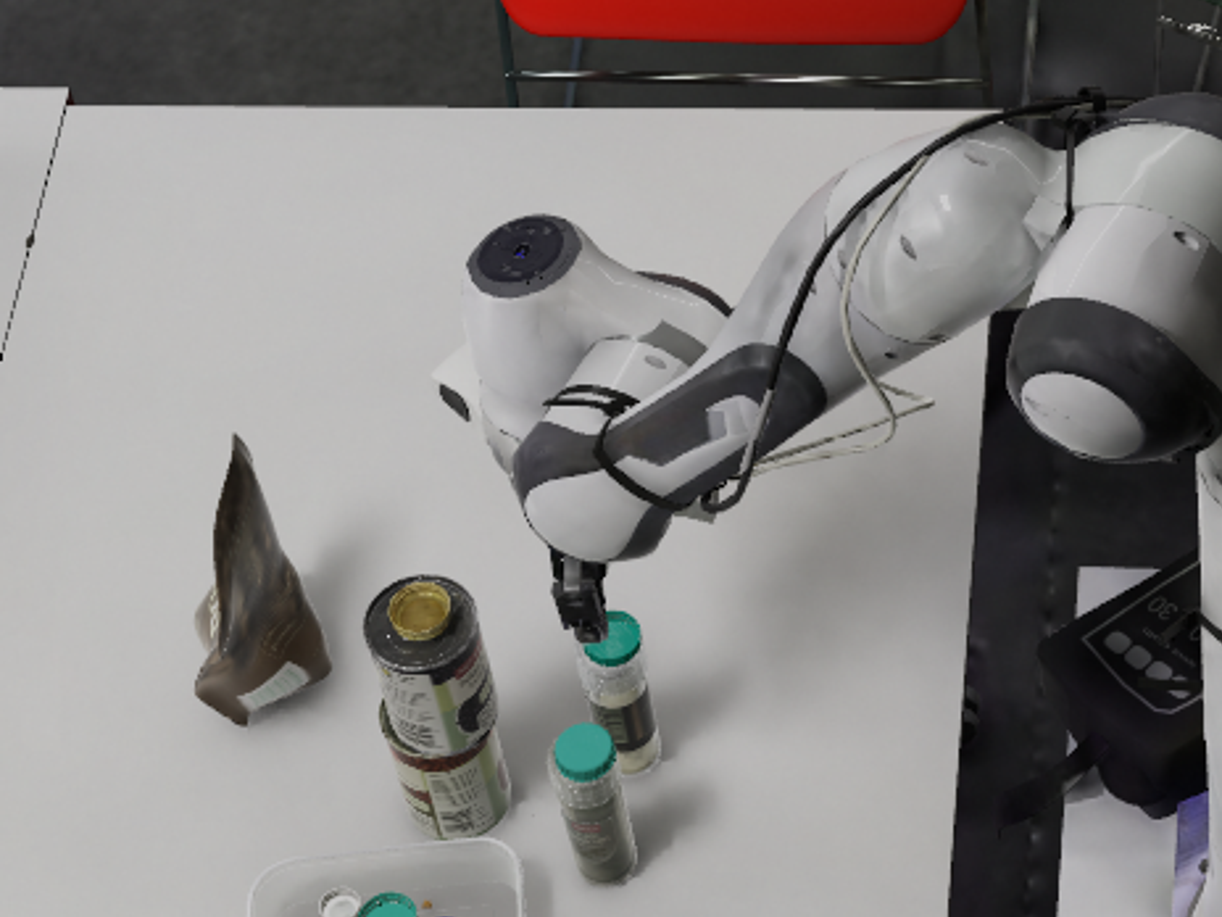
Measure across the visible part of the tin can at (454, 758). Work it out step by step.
Real span ~ 7.2 cm
Edges: (397, 777), (499, 744)
Span in pixels = sqrt((499 - 397)**2 + (777 - 744)**2) = 107 px
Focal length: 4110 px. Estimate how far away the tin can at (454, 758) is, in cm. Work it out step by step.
Distance from the camera = focal length * real span / span in pixels = 4110 * 7.2 / 107 = 276.6 cm
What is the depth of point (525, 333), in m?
2.44
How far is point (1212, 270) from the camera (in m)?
2.14
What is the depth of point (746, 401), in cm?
228.2
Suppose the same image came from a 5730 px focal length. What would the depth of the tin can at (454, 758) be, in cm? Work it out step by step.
Distance from the camera = focal length * real span / span in pixels = 5730 * 7.2 / 107 = 385.6 cm
